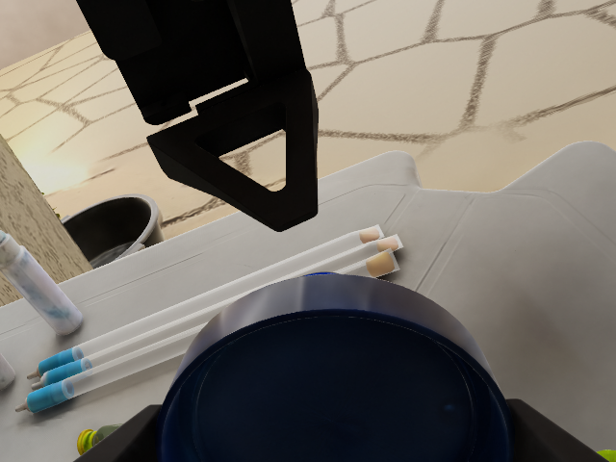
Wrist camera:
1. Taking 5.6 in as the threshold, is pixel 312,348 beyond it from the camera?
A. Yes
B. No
B. No
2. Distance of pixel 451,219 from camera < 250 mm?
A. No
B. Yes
A. No
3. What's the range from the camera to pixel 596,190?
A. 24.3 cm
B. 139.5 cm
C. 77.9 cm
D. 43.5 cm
D. 43.5 cm
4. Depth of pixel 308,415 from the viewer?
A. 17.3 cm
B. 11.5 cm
B. 11.5 cm
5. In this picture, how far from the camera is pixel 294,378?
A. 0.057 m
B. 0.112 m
B. 0.112 m
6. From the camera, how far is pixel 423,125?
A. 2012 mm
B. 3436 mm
A. 2012 mm
